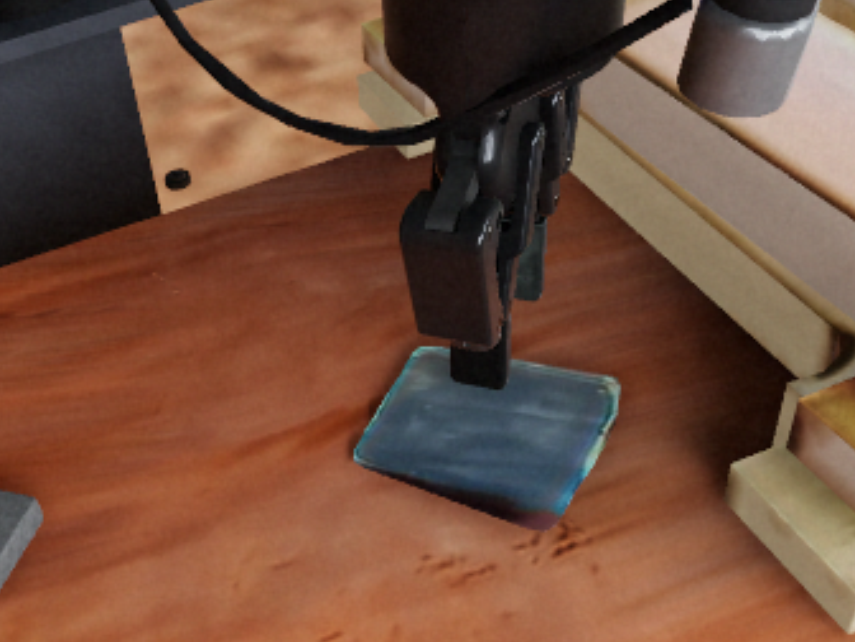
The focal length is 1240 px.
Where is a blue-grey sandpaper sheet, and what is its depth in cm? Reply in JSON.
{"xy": [520, 464], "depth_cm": 45.8}
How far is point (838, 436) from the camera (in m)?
0.381
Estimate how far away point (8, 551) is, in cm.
45.7
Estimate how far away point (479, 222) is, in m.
0.374
